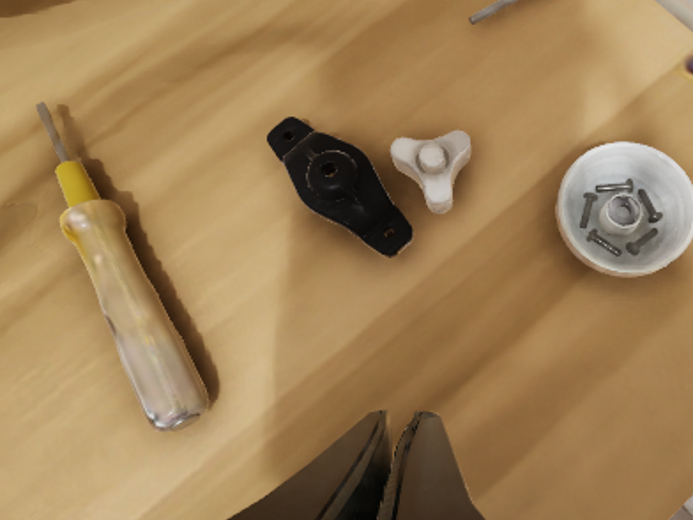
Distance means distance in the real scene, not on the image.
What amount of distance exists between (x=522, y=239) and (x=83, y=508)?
14.3cm

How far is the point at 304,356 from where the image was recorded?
0.547 feet

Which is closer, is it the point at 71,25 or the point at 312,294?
the point at 312,294

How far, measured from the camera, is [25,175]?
20.5 centimetres

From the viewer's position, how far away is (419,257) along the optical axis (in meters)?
0.17

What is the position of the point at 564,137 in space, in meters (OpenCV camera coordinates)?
(0.070, -0.039, 0.165)

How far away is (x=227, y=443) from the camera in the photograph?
0.17m

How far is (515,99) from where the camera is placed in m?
0.17

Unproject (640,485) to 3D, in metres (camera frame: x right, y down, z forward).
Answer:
(0.079, 0.060, 0.135)

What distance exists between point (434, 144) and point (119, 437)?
0.400ft

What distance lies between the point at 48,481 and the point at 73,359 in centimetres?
3.3

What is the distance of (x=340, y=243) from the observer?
6.83 inches

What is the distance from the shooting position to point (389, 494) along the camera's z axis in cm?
6.0

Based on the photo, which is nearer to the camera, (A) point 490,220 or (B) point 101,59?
(A) point 490,220

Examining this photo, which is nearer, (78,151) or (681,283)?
(681,283)

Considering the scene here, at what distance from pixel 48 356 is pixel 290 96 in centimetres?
10.7

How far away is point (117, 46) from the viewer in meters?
0.21
